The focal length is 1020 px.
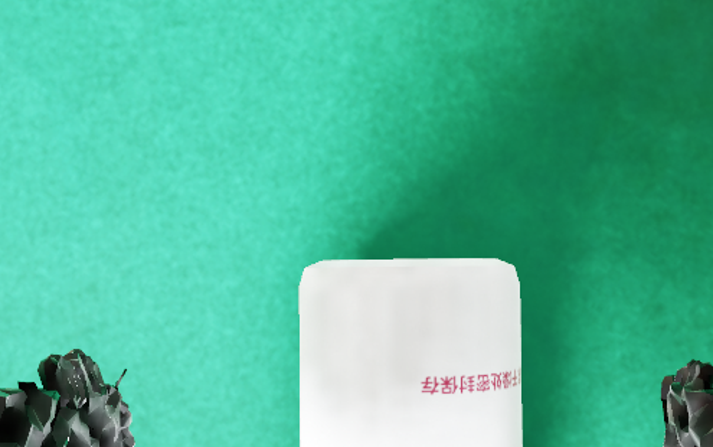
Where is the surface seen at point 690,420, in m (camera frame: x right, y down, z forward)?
(0.030, 0.018, 0.091)

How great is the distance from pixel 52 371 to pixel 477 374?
50 millimetres

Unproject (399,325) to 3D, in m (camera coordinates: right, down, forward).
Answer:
(0.005, 0.011, 0.112)

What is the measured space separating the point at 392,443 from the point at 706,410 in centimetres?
3.6

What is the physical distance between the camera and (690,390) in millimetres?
92

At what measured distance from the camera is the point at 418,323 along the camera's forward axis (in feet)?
0.369

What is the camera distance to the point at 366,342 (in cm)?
11.3

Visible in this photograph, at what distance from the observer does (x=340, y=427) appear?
0.376 ft

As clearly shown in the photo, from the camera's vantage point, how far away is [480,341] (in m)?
0.114

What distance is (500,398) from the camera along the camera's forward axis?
11.6cm

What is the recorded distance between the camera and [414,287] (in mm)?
113

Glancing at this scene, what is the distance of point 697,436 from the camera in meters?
0.089

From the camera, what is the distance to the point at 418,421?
11.2 cm

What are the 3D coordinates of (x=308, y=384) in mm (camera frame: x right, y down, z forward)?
(-6, 19, 120)
